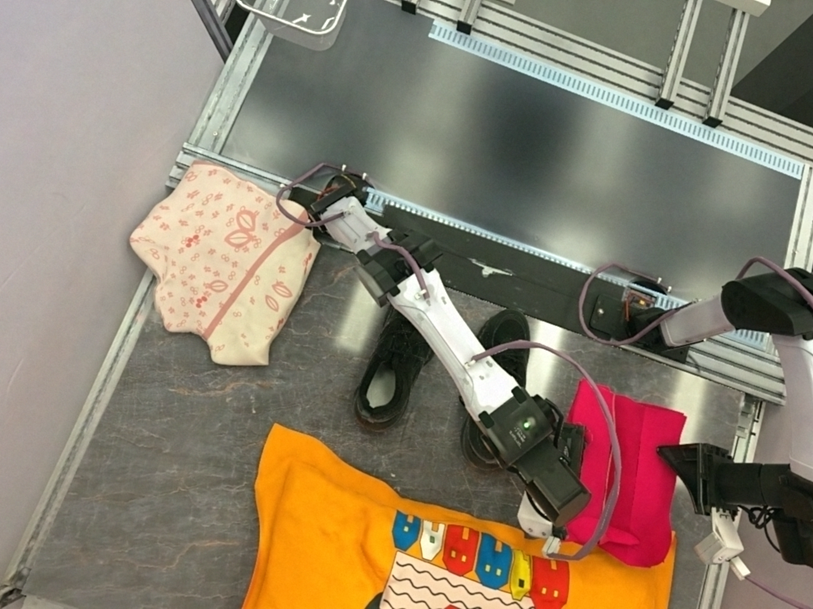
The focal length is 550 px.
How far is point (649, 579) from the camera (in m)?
0.926
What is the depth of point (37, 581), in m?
0.876
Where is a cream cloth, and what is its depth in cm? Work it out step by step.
Position in the image: (239, 278)
Endpoints: (149, 214), (291, 310)
Span in the image = sqrt((291 - 149)**2 + (310 - 214)**2) = 171 px
True span ~ 28.9 cm
Distance from the camera = focal length * true span / span in the image = 550 * 28.9 / 171 = 93.0 cm
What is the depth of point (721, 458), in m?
0.790
